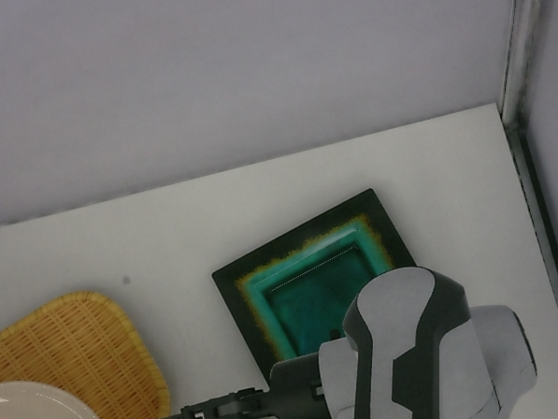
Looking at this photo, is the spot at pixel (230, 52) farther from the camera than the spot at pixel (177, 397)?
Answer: no
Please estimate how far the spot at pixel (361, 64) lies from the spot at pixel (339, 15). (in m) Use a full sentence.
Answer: The distance from the spot at pixel (361, 64) to the spot at pixel (339, 15) is 0.13 metres.
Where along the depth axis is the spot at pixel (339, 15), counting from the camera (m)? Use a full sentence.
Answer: The spot at pixel (339, 15) appears at a camera distance of 1.25 metres.
